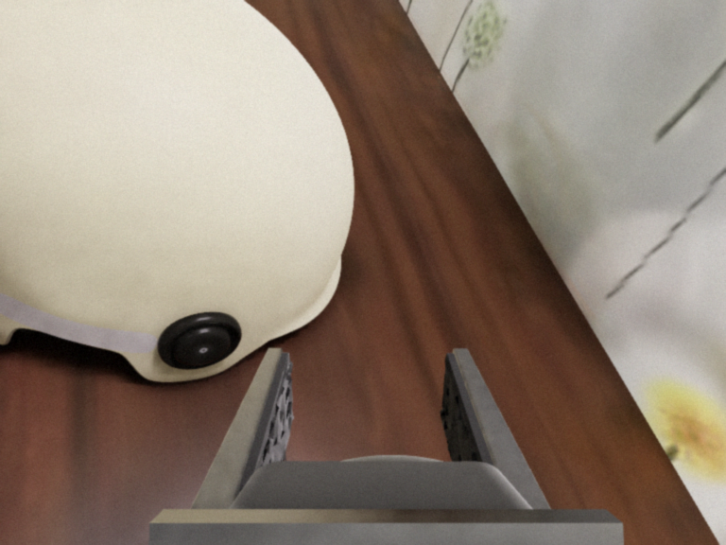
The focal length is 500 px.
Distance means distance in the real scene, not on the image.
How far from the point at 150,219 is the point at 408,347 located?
205mm

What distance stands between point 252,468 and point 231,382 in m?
0.20

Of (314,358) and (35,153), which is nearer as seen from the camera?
(35,153)

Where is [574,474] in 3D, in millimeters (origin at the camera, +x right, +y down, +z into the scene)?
(145, 138, 341)

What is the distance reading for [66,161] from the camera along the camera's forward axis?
0.611 ft

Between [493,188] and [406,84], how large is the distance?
0.17m

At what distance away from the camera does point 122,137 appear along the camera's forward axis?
0.19 metres

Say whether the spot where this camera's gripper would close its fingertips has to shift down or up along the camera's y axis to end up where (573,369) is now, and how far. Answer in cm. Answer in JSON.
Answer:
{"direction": "down", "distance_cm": 4.5}

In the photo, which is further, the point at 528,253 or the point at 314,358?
the point at 528,253

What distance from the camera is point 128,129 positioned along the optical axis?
0.19 metres

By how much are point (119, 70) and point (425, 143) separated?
36.5 cm

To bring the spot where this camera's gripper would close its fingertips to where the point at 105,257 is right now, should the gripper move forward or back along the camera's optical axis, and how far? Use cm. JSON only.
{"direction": "forward", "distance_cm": 6.1}

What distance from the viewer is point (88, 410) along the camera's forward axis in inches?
9.91

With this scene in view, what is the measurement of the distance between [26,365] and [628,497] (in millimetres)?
383

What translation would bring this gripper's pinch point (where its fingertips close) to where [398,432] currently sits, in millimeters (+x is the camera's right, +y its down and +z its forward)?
(21, 67, 166)

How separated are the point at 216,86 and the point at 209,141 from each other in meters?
0.03

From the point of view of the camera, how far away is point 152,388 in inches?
10.62

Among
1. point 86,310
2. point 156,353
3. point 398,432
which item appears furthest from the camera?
point 398,432

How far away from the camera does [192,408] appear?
27.1cm

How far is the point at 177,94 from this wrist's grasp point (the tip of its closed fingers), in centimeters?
14.0

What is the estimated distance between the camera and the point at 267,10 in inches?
21.78

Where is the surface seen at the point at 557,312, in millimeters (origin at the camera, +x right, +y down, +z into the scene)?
(170, 35, 435)

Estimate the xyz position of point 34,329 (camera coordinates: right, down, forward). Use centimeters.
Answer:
(-15.1, 2.6, 22.9)

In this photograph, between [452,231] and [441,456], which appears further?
[452,231]

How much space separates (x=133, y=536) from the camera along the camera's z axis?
228mm

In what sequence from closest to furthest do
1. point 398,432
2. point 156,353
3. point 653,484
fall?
point 156,353 → point 398,432 → point 653,484

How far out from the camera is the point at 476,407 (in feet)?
0.37
